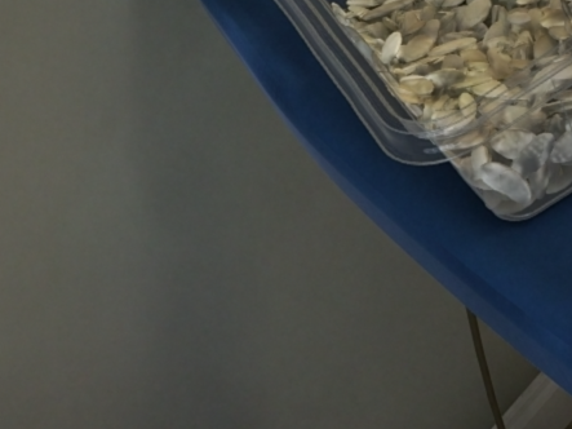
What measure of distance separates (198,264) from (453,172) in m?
0.594

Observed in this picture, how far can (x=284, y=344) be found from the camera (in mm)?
1100

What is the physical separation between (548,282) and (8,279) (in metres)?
0.610

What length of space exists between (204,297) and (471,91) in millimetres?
647

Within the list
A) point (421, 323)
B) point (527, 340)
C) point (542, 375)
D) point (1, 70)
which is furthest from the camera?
point (542, 375)

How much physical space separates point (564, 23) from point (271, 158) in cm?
62.6

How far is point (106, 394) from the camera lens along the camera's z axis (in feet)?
3.272

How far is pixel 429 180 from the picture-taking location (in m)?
0.437

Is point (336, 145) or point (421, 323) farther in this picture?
point (421, 323)

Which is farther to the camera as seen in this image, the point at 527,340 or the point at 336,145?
the point at 336,145

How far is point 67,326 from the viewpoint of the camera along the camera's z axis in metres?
0.949

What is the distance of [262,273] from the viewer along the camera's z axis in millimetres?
1053

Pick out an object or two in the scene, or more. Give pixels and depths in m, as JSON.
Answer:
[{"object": "pumpkin seeds", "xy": [499, 30], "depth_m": 0.424}]

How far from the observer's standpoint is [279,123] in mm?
1004

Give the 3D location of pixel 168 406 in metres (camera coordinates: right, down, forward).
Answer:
(-0.110, 0.179, 1.043)

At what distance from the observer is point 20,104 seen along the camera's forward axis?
33.64 inches

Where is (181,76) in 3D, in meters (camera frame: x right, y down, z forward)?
(-0.087, -0.115, 0.929)

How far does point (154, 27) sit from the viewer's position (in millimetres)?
899
